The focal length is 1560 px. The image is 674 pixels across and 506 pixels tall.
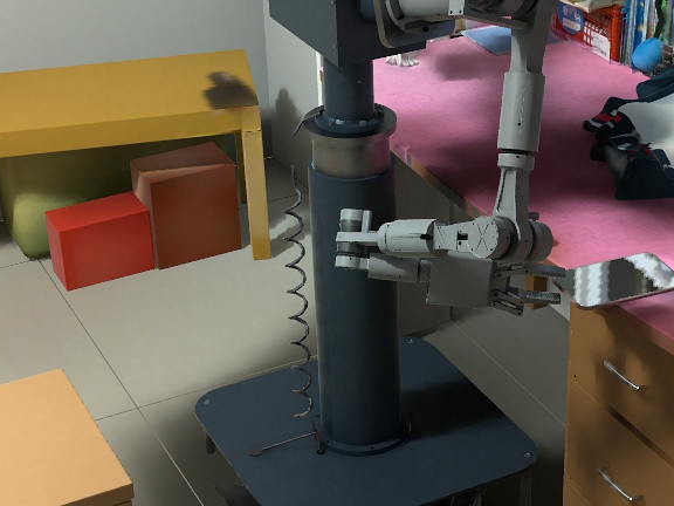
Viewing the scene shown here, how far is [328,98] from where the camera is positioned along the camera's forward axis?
8.676ft

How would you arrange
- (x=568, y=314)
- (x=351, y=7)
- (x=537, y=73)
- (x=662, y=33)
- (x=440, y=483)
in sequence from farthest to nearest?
1. (x=568, y=314)
2. (x=662, y=33)
3. (x=440, y=483)
4. (x=351, y=7)
5. (x=537, y=73)

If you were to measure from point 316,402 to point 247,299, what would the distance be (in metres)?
0.894

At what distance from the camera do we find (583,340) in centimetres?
263.8

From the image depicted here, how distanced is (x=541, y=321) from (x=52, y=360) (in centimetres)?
117.9

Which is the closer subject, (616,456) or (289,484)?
(616,456)

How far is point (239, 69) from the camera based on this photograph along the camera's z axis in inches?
161.46

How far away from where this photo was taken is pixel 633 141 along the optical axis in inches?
110.71

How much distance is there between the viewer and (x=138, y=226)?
401.4 centimetres

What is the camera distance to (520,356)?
3649mm

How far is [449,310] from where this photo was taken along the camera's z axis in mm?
3782

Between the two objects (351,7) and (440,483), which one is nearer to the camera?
(351,7)

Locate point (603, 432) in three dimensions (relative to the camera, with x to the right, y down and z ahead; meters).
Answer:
(0.454, 0.306, 2.652)

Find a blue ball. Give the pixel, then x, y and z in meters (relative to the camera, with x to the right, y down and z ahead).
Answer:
(642, 60), at (0.616, -0.388, 3.130)

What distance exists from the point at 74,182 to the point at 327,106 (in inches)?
62.07

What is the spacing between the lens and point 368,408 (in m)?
2.883

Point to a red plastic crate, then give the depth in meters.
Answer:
(613, 48), 3.248 meters

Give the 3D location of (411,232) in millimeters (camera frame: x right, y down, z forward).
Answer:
(111, -31, 2328)

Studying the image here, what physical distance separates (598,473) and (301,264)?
1527mm
